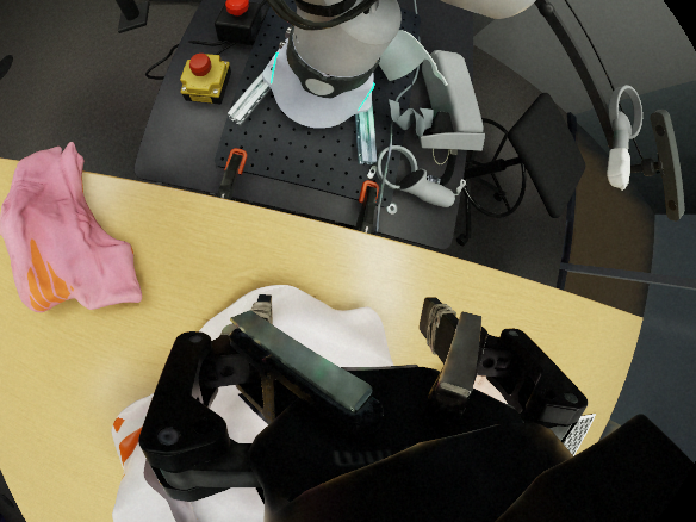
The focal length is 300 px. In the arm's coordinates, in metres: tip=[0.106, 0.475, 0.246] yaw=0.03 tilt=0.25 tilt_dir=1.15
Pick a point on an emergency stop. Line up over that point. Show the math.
Emergency stop: pixel (196, 78)
Where the gripper would land: (303, 269)
Error right in the image ≈ -0.175 m
Error up in the image ≈ 0.287 m
Image right, in the arm's axes = (cos(yaw), sin(yaw)) = (cos(0.03), sin(0.03)) = (1.000, 0.030)
Image up, in the arm's axes = (-sin(yaw), cos(yaw)) = (-0.030, 1.000)
Move = error right * image right + error up * image up = -0.175 * (1.000, 0.030) + 0.287 * (-0.030, 1.000) = (-0.184, 0.282) m
Goal = tip + move = (0.106, 0.475) + (-0.184, 0.282) = (-0.078, 0.757) m
Distance to move = sqrt((-0.184)^2 + 0.282^2) = 0.337 m
Lined up before the move (within 0.02 m)? 0.337 >= 0.02, so no
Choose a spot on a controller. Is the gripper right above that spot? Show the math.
Controller: pixel (443, 194)
Where the gripper would land: (303, 269)
Error right in the image ≈ 0.254 m
Error up in the image ≈ 0.124 m
Image right, in the arm's axes = (cos(yaw), sin(yaw)) = (cos(0.03), sin(0.03)) = (1.000, 0.030)
Image up, in the arm's axes = (-sin(yaw), cos(yaw)) = (-0.030, 1.000)
Move = error right * image right + error up * image up = 0.254 * (1.000, 0.030) + 0.124 * (-0.030, 1.000) = (0.250, 0.132) m
Goal = tip + move = (0.106, 0.475) + (0.250, 0.132) = (0.356, 0.607) m
Distance to move = sqrt(0.250^2 + 0.132^2) = 0.283 m
Lined up (within 0.02 m)? 0.283 >= 0.02, so no
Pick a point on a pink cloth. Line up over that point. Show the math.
Pink cloth: pixel (36, 206)
Where the gripper would land: (303, 269)
Error right in the image ≈ -0.329 m
Error up in the image ≈ 0.067 m
Image right, in the arm's axes = (cos(yaw), sin(yaw)) = (cos(0.03), sin(0.03)) = (1.000, 0.030)
Image up, in the arm's axes = (-sin(yaw), cos(yaw)) = (-0.030, 1.000)
Move = error right * image right + error up * image up = -0.329 * (1.000, 0.030) + 0.067 * (-0.030, 1.000) = (-0.331, 0.057) m
Goal = tip + move = (0.106, 0.475) + (-0.331, 0.057) = (-0.225, 0.532) m
Distance to move = sqrt((-0.331)^2 + 0.057^2) = 0.336 m
Lined up before the move (within 0.02 m)? 0.336 >= 0.02, so no
